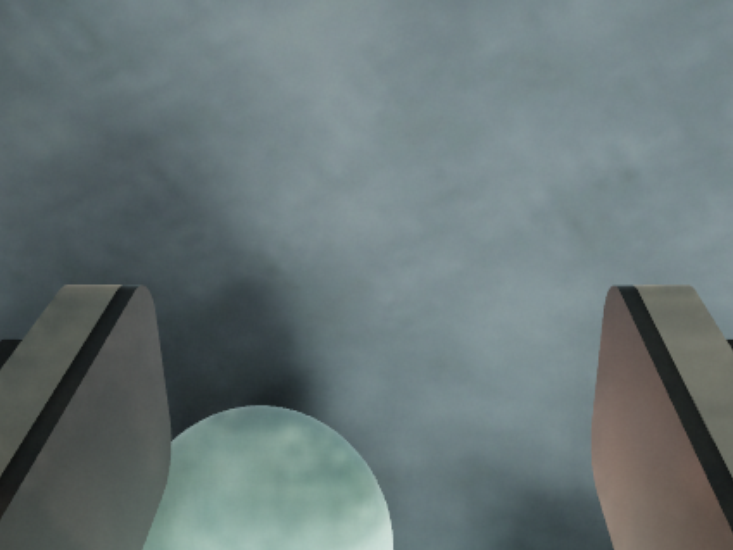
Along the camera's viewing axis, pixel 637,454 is 7.6 cm out.
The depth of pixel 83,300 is 8.2 cm.
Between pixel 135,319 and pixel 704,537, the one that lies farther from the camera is pixel 135,319.
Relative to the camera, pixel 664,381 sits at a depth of 6.9 cm.
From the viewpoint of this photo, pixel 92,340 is 7.6 cm away.
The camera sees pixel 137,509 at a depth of 8.5 cm.
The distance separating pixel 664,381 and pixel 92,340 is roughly 4.4 cm.
